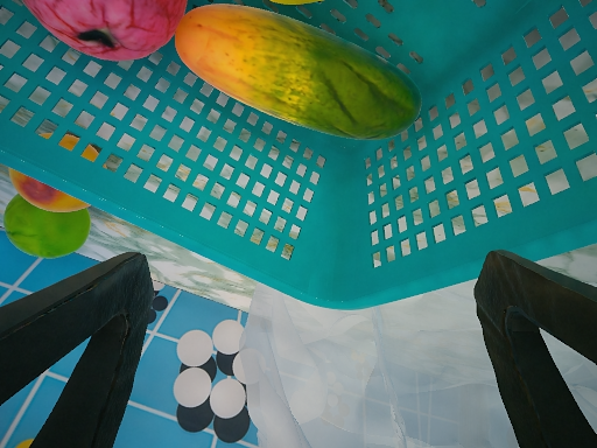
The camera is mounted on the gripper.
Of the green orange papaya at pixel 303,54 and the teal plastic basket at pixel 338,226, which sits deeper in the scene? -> the teal plastic basket
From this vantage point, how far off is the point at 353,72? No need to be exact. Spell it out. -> sixteen centimetres
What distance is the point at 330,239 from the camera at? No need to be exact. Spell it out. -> twenty-three centimetres
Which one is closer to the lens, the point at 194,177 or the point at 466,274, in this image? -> the point at 466,274
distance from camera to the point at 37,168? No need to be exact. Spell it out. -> seventeen centimetres
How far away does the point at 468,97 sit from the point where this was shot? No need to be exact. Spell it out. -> eighteen centimetres
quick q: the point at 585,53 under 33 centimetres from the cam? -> yes
